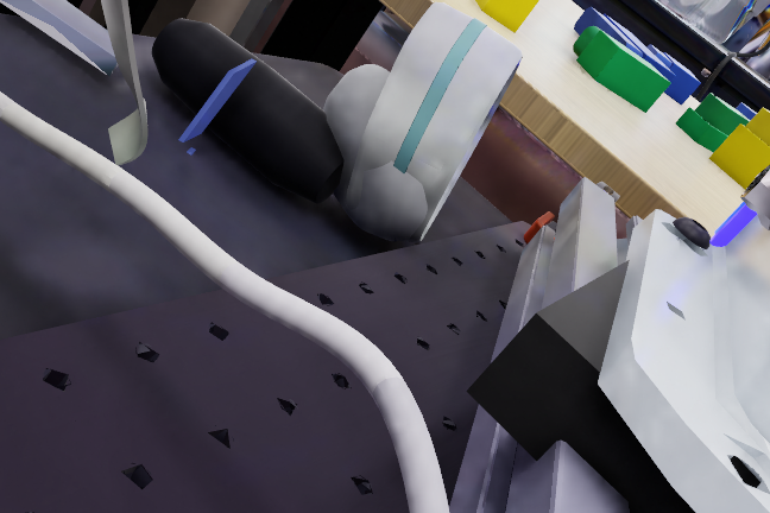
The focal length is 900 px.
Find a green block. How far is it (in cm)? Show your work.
Location: (629, 80)
Endpoints: (576, 40), (659, 97)
Apparent size = sqrt((659 - 576)^2 + (97 - 40)^2) = 101 px
Actual size ≈ 8.4 cm
Depth = focal length * actual size / apparent size = 900 * 8.4 / 101 = 74.9 cm
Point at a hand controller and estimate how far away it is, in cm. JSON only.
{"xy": [410, 135], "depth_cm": 30.7}
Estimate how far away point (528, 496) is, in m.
0.17
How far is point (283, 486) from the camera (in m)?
0.19
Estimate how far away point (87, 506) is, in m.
0.15
